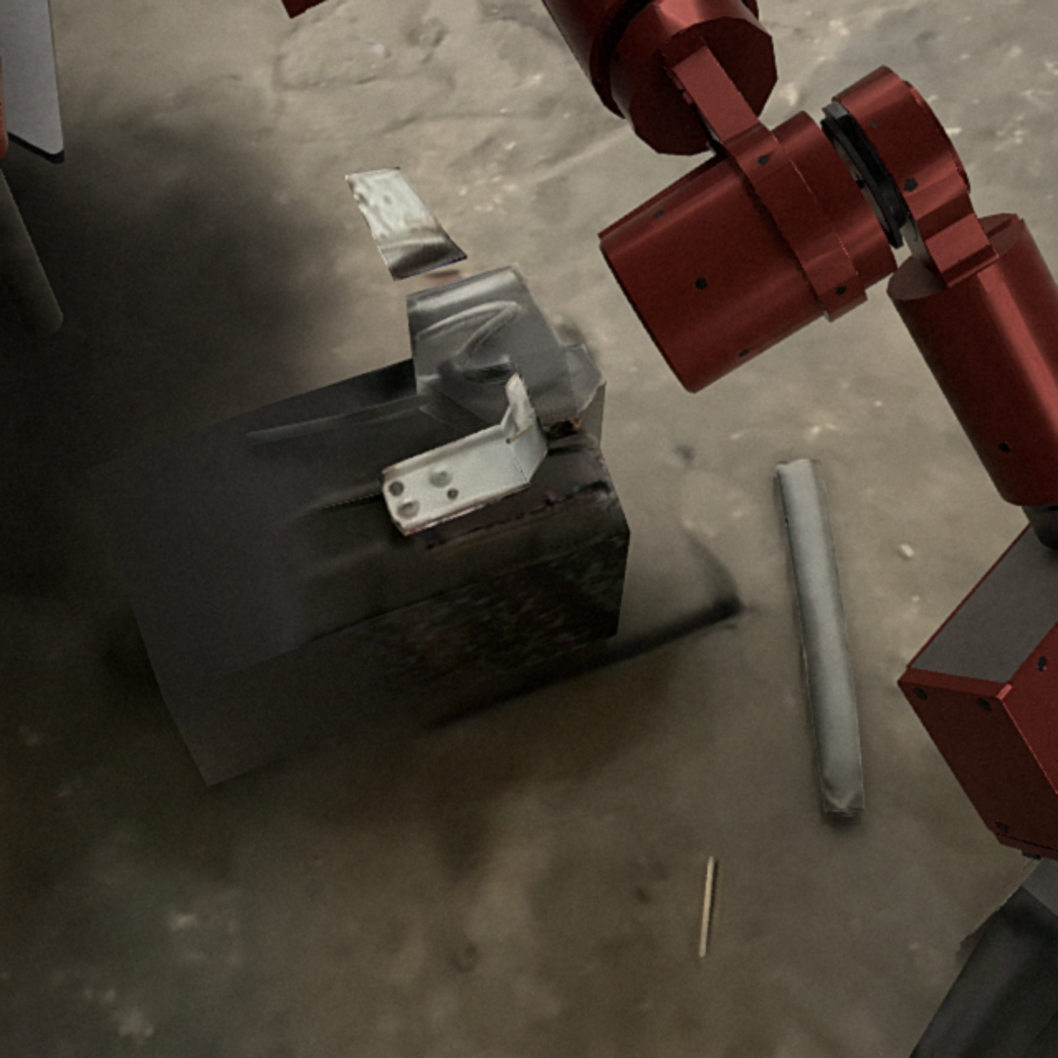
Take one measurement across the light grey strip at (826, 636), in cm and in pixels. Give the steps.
True span: about 2.3 cm
Edges: (802, 640), (846, 634)
Span in pixels = sqrt((846 - 802)^2 + (640 - 634)^2) = 44 px
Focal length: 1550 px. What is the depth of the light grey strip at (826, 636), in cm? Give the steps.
Depth = focal length * true span / span in pixels = 1550 * 2.3 / 44 = 81.0 cm
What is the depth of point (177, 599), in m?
0.691
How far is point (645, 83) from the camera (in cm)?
48.1
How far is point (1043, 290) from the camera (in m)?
0.444
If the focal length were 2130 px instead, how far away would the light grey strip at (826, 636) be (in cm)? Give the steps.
Depth = focal length * true span / span in pixels = 2130 * 2.3 / 44 = 111.3 cm
